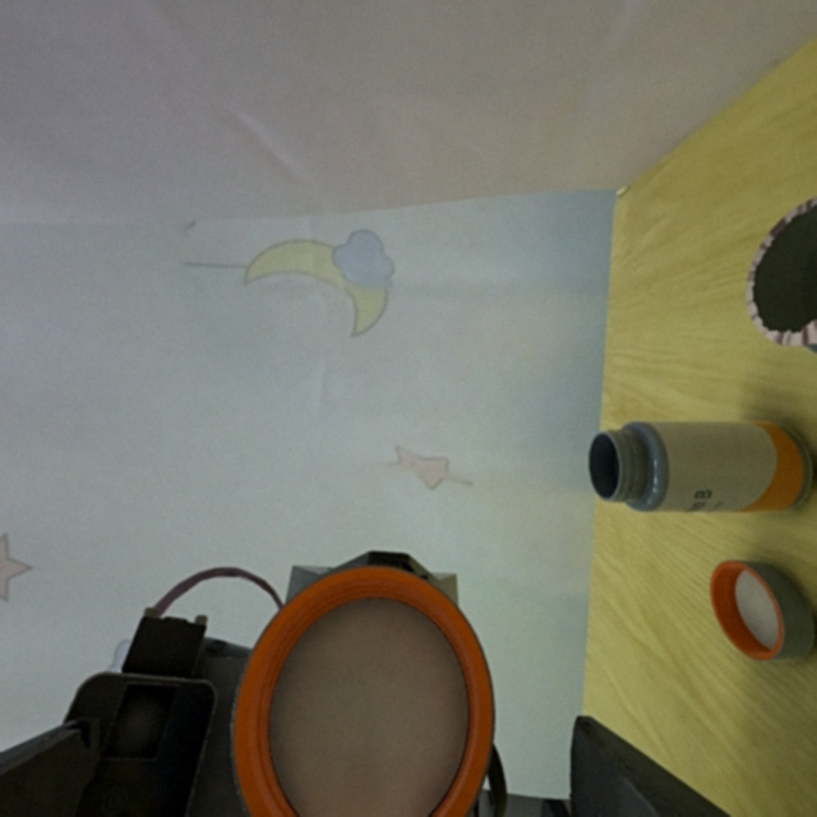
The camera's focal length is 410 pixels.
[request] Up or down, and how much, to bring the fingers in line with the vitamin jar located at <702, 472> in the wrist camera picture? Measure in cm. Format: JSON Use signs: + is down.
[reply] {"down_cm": -2.0}
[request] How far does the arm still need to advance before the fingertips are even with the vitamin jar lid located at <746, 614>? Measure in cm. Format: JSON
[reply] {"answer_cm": 15.9}
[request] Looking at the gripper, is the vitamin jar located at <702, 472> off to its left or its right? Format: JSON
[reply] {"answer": "right"}
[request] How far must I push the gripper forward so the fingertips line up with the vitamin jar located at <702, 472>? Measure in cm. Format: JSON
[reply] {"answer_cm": 13.0}
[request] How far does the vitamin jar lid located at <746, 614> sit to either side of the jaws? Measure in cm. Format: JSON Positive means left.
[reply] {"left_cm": -21.5}
